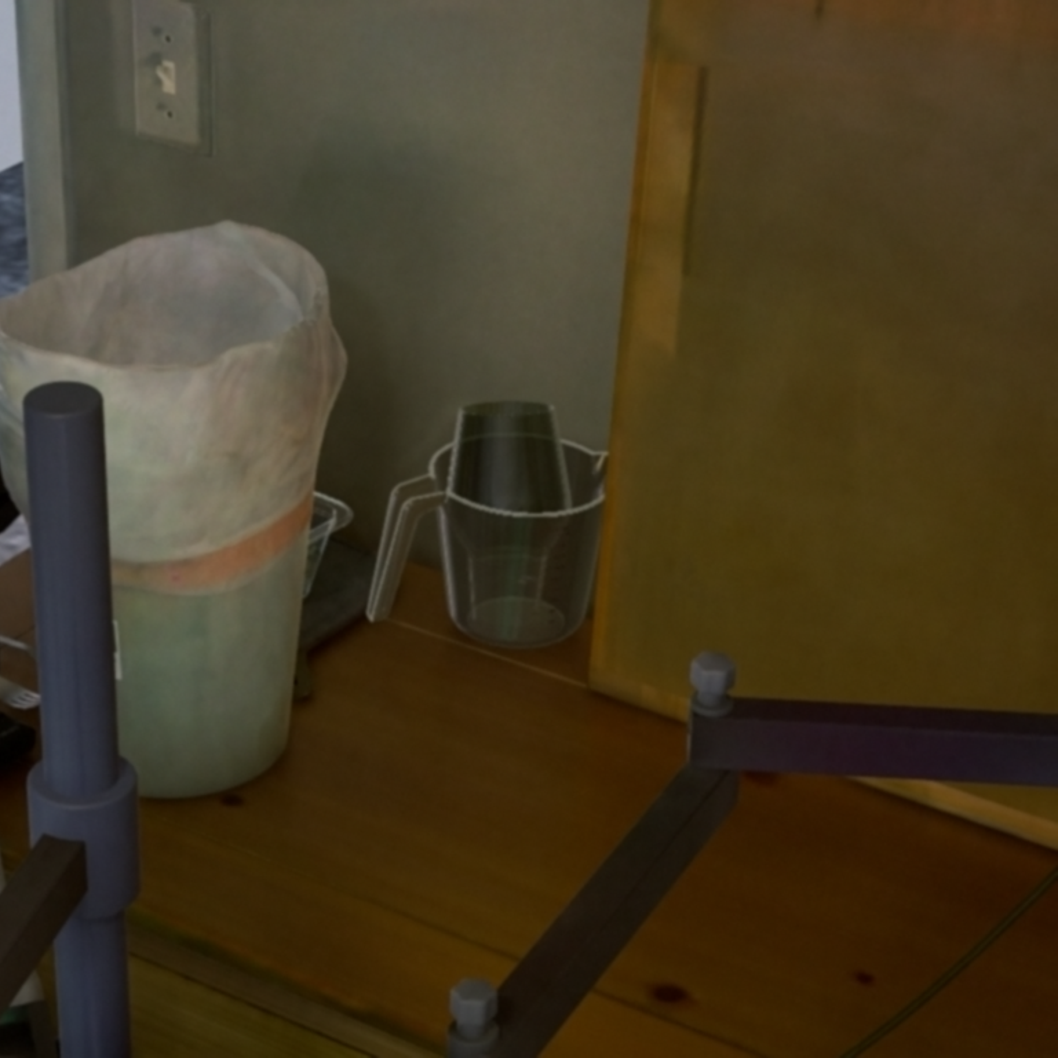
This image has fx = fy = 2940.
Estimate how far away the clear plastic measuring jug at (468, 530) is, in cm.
211.2
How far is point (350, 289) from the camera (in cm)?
222.4
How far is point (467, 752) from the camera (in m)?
2.014
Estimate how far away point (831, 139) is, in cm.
184.3
